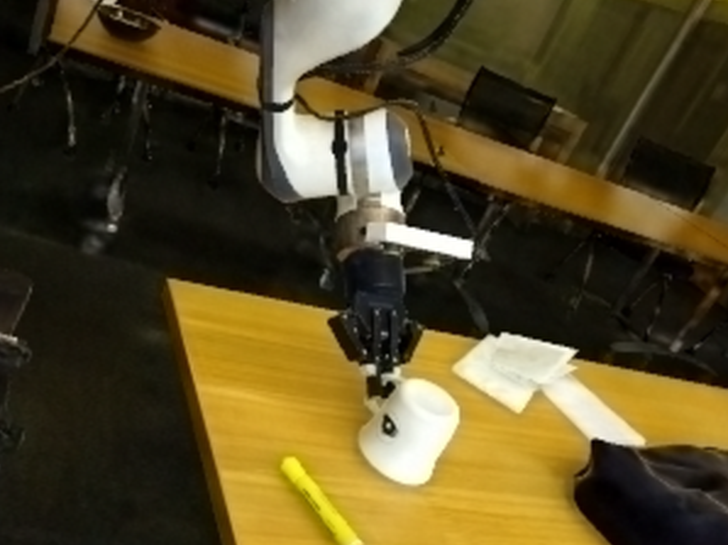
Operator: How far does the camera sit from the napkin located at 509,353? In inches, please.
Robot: 47.8
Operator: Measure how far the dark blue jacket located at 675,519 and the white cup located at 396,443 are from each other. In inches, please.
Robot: 13.7
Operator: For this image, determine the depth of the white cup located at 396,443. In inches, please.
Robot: 31.7
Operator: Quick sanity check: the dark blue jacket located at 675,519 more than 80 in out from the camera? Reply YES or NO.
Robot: NO
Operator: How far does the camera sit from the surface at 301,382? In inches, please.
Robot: 36.1
